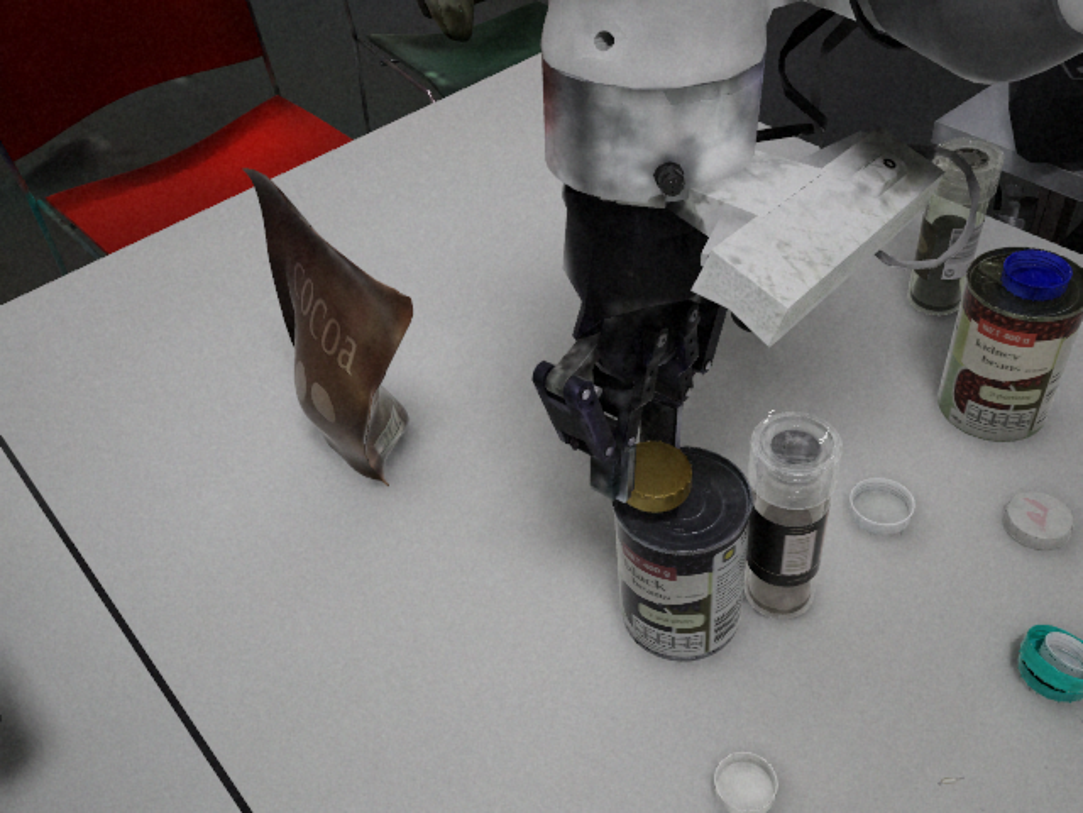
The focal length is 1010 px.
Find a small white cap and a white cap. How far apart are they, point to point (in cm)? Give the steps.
Small white cap: pixel (736, 790), depth ≈ 53.2 cm
White cap: pixel (874, 500), depth ≈ 66.3 cm
Difference in the image plane ≈ 18.2 cm
Depth difference = 66.3 - 53.2 = 13.1 cm
Distance = √(difference in the image plane² + depth difference²) = √(18.2² + 13.1²) = 22.4 cm
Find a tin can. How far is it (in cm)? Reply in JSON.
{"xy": [1021, 358], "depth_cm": 63.8}
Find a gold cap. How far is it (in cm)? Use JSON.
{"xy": [669, 468], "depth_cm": 52.5}
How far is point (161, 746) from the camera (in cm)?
58.3
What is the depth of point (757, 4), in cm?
37.1
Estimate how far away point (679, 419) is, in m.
0.527
